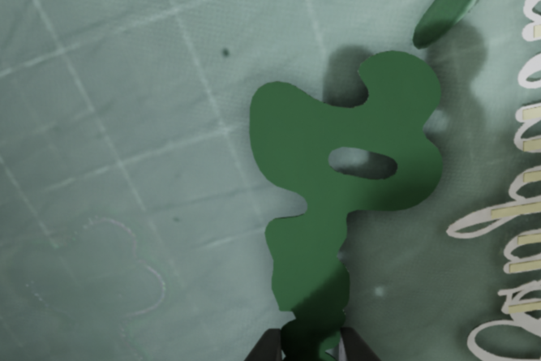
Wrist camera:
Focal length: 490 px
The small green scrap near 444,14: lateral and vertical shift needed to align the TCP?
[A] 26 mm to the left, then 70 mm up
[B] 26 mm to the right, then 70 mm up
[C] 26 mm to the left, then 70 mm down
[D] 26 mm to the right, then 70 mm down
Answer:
B
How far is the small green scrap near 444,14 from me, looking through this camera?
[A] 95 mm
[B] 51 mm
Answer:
A
